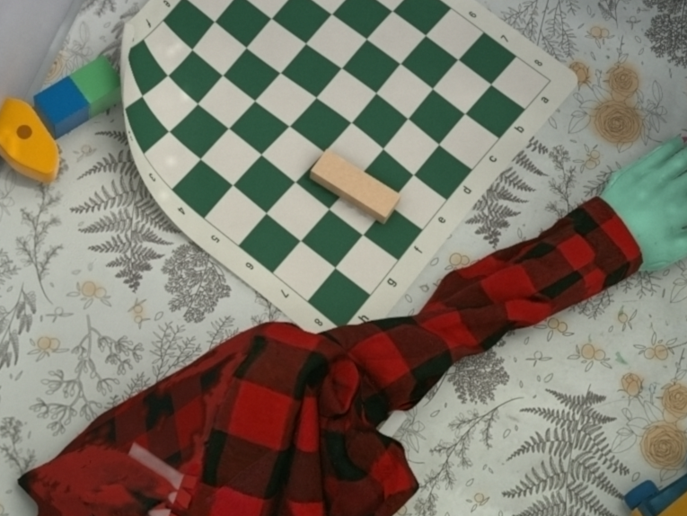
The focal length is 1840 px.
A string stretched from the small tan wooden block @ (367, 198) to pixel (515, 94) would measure 0.6ft.
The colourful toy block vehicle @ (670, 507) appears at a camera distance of 4.6ft.
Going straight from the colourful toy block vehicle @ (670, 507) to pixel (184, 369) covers 1.3ft.
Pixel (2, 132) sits 5.0ft from the camera.
